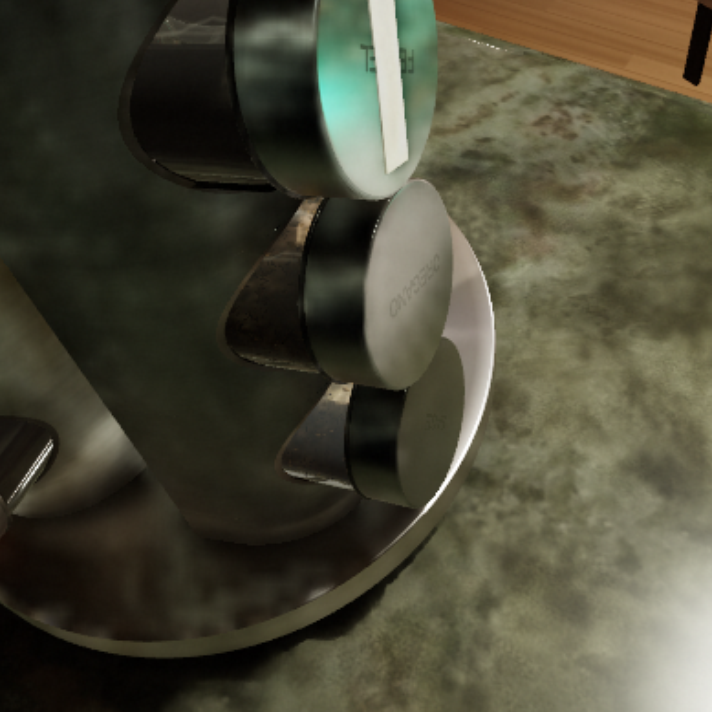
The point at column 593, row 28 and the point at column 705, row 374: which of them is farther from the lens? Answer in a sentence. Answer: The point at column 593, row 28 is deeper.
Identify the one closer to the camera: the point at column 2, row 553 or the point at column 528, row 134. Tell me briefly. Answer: The point at column 2, row 553.
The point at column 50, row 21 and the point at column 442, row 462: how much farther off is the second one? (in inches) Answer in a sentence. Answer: The gap is 4.8 in.
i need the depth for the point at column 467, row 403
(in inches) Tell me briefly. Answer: Roughly 10.9 in from the viewpoint.
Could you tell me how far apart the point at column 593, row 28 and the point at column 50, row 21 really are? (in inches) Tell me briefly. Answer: 75.1 in or so.
